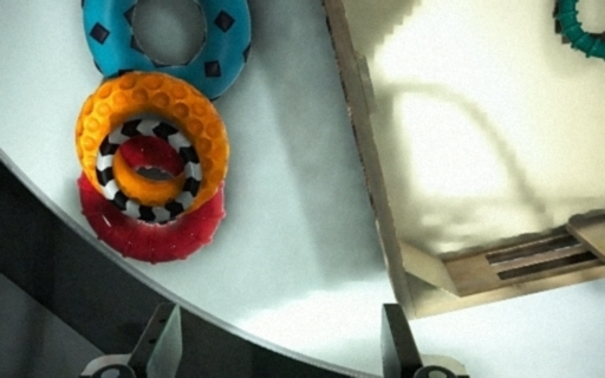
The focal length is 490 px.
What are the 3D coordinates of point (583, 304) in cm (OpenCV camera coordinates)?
(20.5, 8.4, 35.8)

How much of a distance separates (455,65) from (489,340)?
0.684ft

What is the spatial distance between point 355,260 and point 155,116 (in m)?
0.169

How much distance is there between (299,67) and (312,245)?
0.123 meters

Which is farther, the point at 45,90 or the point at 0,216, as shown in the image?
the point at 0,216

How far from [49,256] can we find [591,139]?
162.2 centimetres

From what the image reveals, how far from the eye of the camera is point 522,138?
1.031ft

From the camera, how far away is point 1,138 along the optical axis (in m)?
0.326

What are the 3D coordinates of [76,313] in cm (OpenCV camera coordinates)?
(-75.7, 41.7, 163.6)

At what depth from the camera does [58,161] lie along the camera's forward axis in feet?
1.084

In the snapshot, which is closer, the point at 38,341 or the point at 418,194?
the point at 418,194

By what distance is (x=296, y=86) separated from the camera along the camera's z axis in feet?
1.019

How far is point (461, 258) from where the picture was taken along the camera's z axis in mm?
337

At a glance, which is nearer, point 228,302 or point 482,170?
point 482,170

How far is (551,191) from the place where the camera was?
32.6cm

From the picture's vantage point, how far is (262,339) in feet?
1.228

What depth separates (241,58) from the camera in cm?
28.5
